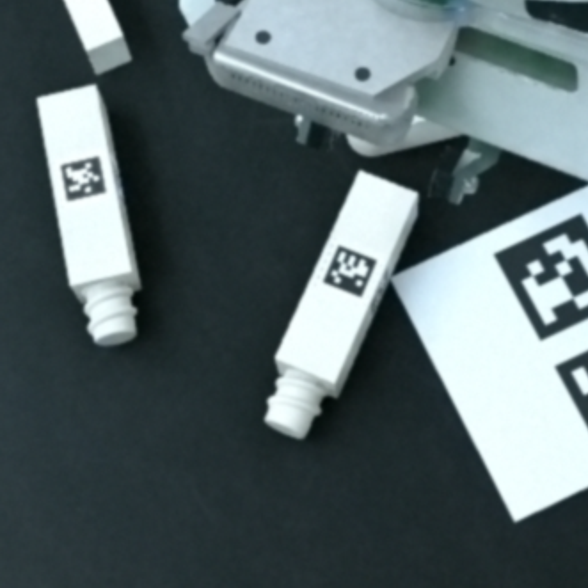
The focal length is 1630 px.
I'd like to know the width of the white desk leg near <294, 405>. Tell me briefly. -> Close to 35 millimetres.
length the white desk leg near <294, 405> please
Tell me briefly. -> Approximately 128 millimetres.
Tell me the distance from the viewpoint to the white desk leg near <294, 405>. Tell me briefly. -> Somewhere near 742 millimetres.
